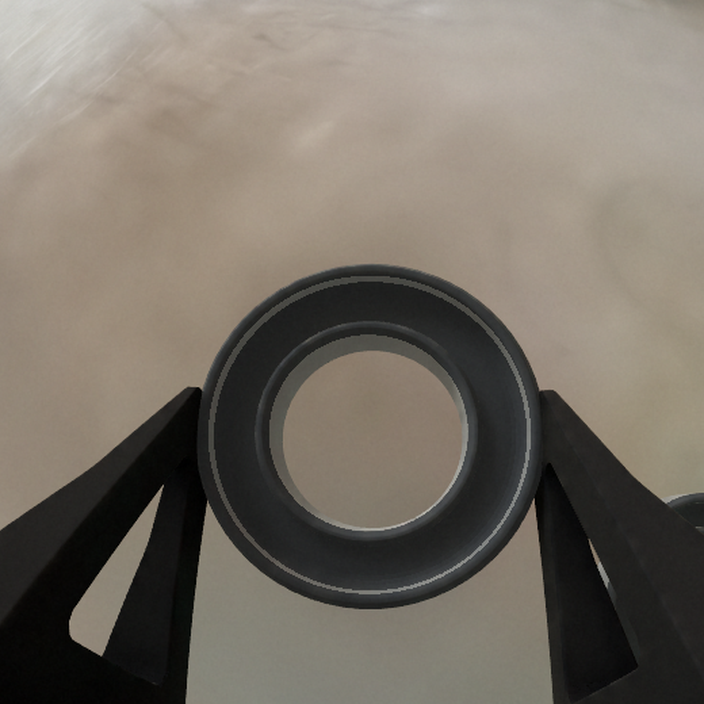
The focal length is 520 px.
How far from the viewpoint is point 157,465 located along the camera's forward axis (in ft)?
0.29

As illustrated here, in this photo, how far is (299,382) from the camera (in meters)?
0.12

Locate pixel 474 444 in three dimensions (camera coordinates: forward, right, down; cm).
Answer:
(10.2, 2.5, 1.9)

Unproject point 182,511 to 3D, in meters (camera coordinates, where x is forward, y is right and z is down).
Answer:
(0.100, -0.035, 0.033)

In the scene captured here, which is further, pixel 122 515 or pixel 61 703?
pixel 122 515

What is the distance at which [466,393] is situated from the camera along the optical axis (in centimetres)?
10.5

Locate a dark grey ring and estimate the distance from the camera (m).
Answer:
(383, 301), 0.117 m

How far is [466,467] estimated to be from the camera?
3.98 inches

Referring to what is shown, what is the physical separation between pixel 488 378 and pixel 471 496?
0.03 metres

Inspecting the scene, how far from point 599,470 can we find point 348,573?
0.06 meters

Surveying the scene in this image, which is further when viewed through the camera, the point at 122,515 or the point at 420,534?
the point at 420,534

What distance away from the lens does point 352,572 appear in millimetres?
100

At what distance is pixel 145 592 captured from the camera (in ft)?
0.30

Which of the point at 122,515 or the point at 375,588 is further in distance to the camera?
the point at 375,588

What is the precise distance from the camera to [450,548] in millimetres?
100

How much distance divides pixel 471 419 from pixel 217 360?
55 mm

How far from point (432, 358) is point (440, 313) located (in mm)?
11

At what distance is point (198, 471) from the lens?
0.347 ft
